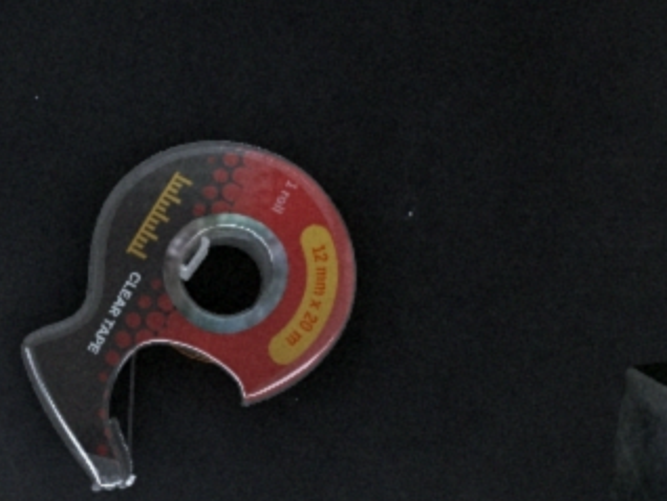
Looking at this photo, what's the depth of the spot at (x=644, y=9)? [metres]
I'd estimate 0.25 metres.

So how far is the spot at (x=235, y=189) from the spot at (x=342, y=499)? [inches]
3 inches or so.

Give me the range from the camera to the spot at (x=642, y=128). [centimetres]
Roughly 23 centimetres from the viewpoint.

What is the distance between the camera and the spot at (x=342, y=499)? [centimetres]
Roughly 18 centimetres.

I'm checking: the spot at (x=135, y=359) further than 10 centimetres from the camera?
yes

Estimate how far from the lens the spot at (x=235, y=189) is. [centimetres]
It's 18 centimetres away.

